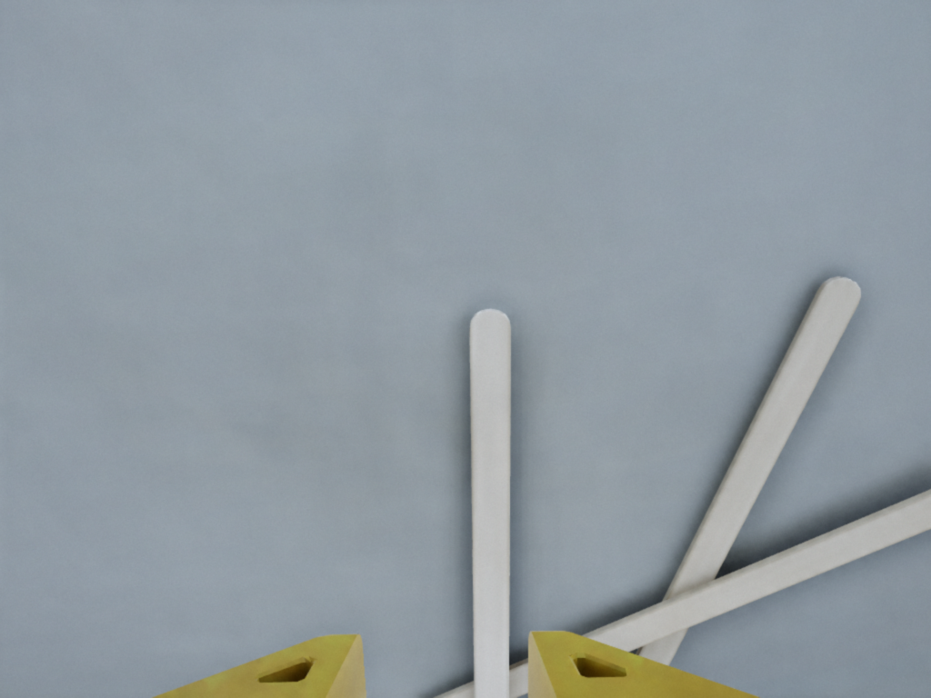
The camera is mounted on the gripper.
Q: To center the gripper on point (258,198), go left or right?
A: left
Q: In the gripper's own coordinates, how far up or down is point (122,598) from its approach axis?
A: down: 0.016 m
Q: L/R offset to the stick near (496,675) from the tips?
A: right: 0.009 m
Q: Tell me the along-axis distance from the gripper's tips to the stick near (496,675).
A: around 0.026 m
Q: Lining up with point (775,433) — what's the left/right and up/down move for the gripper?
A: right: 0.055 m / up: 0.019 m
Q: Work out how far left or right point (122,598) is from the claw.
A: left: 0.060 m
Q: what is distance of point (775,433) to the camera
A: around 0.110 m
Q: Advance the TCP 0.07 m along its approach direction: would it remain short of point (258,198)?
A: no
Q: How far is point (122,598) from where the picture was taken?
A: around 0.124 m
